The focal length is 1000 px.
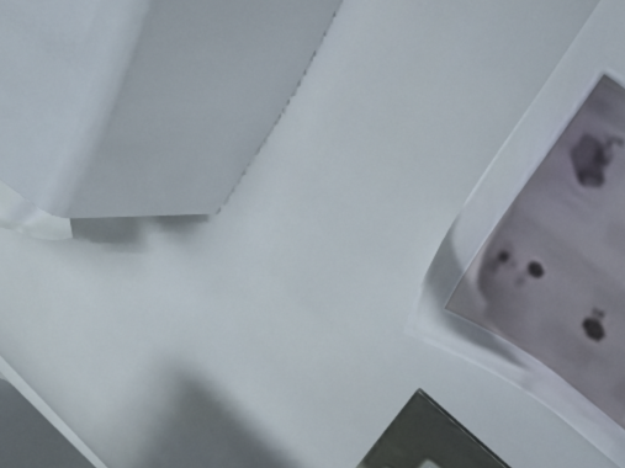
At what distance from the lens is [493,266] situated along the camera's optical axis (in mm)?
442

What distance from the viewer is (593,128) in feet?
1.326

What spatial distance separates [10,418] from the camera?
0.379 meters

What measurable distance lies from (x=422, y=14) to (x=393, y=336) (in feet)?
0.519

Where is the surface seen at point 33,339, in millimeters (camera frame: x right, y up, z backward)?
(-194, -73, -680)

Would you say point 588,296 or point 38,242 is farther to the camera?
point 38,242

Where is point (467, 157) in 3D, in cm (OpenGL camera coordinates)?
(6.7, 3.3, -44.1)

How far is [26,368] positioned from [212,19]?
1.285 feet

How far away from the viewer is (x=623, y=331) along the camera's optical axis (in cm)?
42.5

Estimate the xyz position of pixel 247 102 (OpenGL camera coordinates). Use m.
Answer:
(-0.030, 0.060, -0.459)

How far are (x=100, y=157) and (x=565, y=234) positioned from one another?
0.197 metres

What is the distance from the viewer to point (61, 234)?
1.627ft

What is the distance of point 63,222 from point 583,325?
0.249 m

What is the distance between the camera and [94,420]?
26.39 inches

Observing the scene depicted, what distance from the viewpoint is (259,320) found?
0.547 m

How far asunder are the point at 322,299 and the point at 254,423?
105 mm

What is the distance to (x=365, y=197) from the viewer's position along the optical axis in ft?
1.570

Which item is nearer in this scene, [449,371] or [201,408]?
[449,371]

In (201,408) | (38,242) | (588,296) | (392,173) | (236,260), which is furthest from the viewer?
(38,242)

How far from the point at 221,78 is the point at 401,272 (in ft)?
0.423

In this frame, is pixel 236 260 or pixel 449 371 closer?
pixel 449 371

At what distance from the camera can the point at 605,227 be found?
415 mm

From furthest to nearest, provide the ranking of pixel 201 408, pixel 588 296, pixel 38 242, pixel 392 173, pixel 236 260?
pixel 38 242, pixel 201 408, pixel 236 260, pixel 392 173, pixel 588 296
